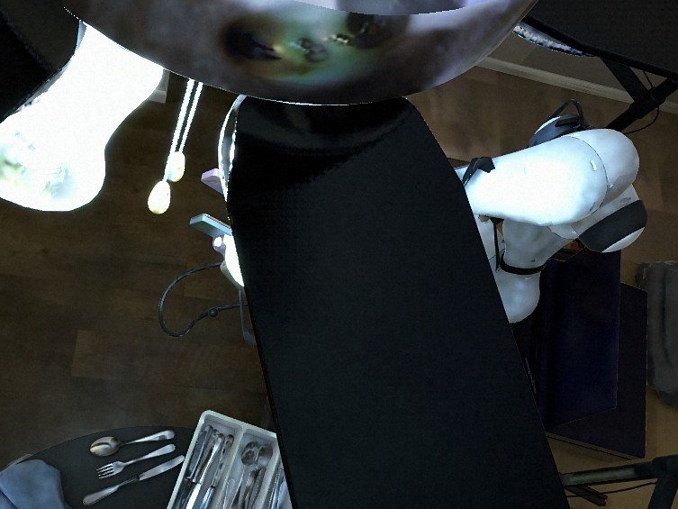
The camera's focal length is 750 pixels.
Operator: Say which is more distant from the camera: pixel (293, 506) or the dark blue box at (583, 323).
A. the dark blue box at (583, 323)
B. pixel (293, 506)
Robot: A
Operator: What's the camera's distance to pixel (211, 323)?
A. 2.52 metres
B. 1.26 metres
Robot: A
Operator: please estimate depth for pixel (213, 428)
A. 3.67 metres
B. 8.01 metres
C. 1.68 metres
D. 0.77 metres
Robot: C
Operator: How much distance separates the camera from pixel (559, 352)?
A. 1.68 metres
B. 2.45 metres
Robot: A
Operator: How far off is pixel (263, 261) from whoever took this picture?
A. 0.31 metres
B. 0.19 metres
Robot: A
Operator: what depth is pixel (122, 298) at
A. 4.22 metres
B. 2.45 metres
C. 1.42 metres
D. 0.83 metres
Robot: B
